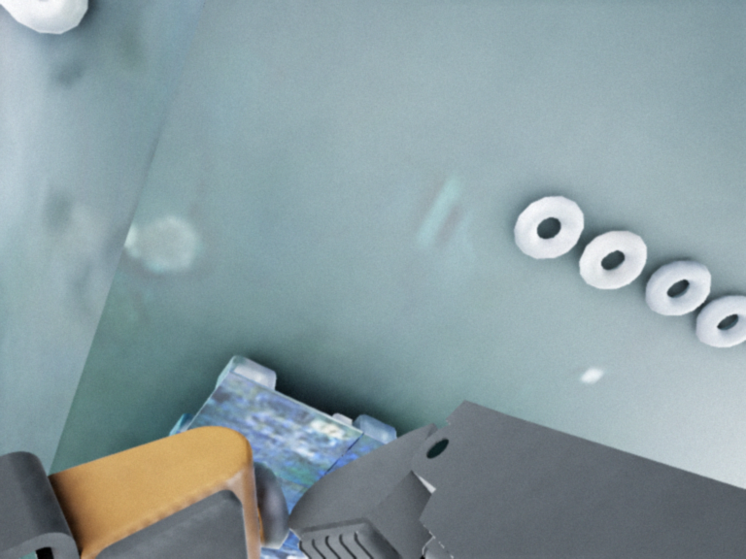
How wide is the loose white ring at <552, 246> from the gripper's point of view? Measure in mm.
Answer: 16 mm.
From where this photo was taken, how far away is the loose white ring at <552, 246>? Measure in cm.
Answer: 13.6 cm.
